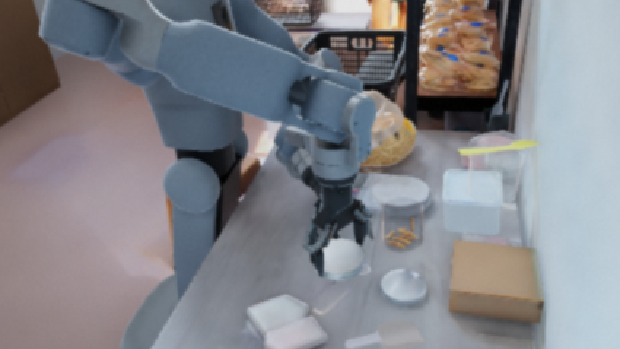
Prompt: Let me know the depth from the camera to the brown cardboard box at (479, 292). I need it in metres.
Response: 1.02 m

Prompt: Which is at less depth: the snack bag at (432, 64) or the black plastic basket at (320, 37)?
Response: the snack bag

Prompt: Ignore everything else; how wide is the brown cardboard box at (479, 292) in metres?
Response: 0.17 m

